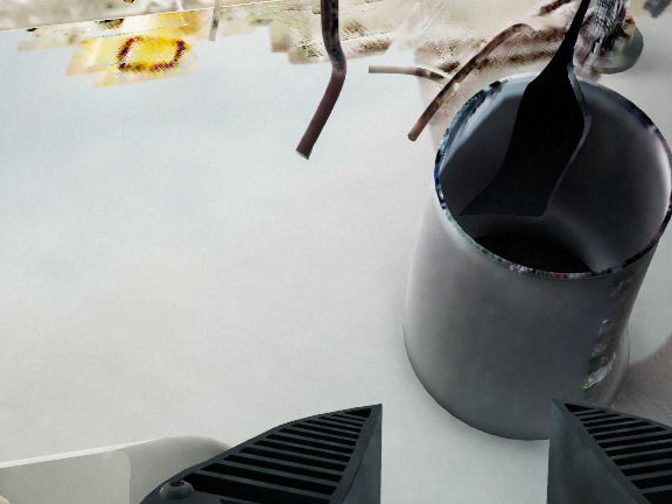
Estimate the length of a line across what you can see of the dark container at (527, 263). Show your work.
Physical size ≈ 12.3 cm
Edges: (484, 432), (584, 78)
Size in the image = √((584 − 484)² + (432 − 78)²) = 368 px
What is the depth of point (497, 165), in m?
0.266
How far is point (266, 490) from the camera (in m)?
0.097
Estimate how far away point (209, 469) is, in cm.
10.4
